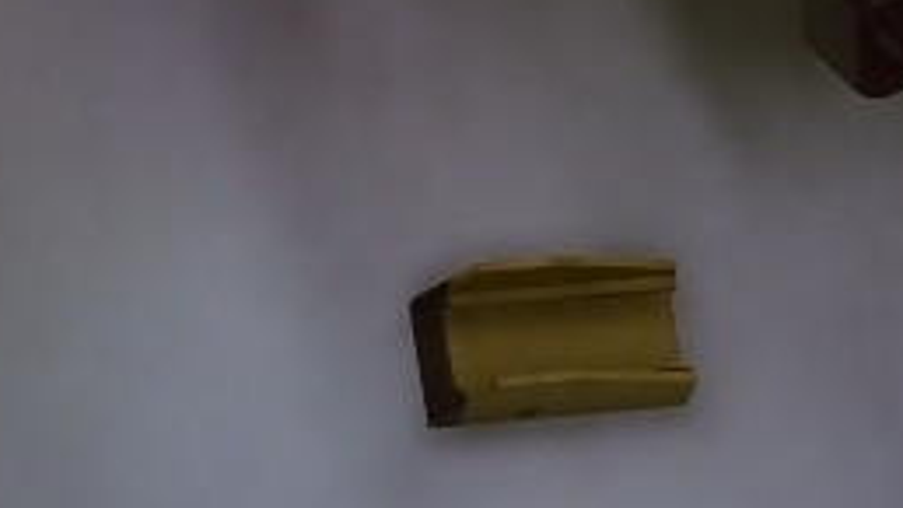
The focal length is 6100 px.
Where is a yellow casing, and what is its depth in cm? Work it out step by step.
Location: (533, 317)
Endpoints: (416, 349), (675, 325)
Apparent span = √((675 − 416)² + (349 − 325)²) = 260 px
Real span ≈ 6.3 cm
Distance from the camera = focal length × real span / apparent span = 6100 × 6.3 / 260 = 147.8 cm
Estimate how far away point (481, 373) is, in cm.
145.8
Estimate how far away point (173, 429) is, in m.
1.443
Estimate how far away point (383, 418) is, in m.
1.453
